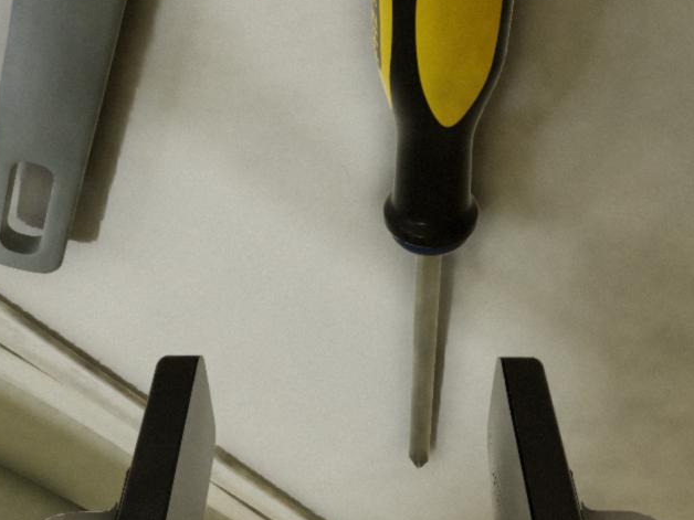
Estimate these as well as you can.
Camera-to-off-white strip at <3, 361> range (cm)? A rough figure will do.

24

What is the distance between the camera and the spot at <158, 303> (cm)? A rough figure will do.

23

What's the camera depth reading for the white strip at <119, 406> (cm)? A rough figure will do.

25

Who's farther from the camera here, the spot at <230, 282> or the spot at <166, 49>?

spot at <230, 282>

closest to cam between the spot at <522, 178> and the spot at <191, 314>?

spot at <522, 178>

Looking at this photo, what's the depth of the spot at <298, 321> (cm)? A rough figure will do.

23

